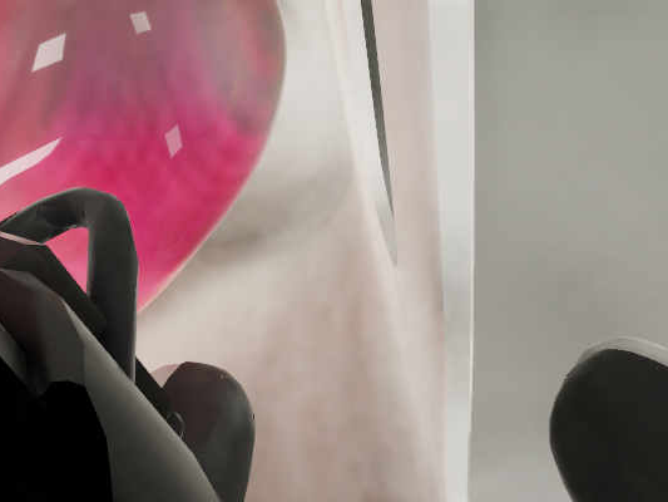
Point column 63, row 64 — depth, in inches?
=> The depth is 3.2 inches.
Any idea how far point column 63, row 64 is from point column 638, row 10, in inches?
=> ~4.7 inches
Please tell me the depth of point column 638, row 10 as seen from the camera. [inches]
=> 5.4 inches.
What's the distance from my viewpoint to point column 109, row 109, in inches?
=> Somewhere near 3.3 inches.
